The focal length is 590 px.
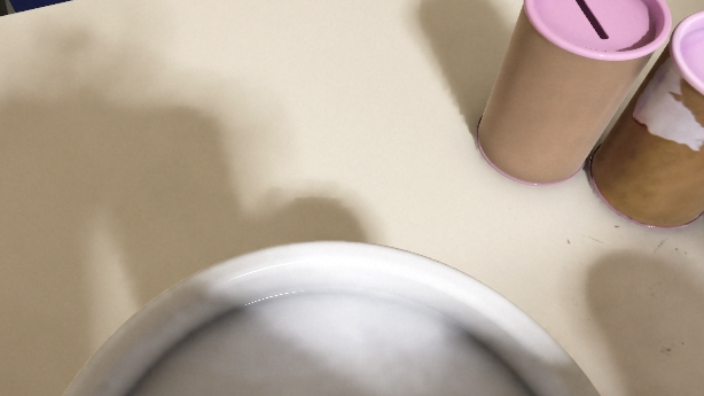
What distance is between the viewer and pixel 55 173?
367mm

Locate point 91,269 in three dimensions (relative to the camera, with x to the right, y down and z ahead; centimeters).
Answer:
(-15.1, 4.1, 33.3)

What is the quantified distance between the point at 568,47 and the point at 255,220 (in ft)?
0.640

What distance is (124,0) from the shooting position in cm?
46.0

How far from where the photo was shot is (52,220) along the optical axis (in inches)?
13.72

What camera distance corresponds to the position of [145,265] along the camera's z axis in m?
0.336

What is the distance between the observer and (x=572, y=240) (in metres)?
0.361

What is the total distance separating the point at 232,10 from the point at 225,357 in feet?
1.380

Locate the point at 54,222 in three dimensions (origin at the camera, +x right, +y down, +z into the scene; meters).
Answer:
(-0.181, 0.015, 0.348)

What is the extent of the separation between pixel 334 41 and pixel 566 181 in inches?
7.62

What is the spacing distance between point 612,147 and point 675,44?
7.3cm

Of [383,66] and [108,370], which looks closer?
[108,370]

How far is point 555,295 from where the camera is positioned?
340 millimetres

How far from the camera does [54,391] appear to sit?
0.965ft

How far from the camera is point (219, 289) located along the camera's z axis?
0.078m

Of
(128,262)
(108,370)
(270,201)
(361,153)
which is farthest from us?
(361,153)

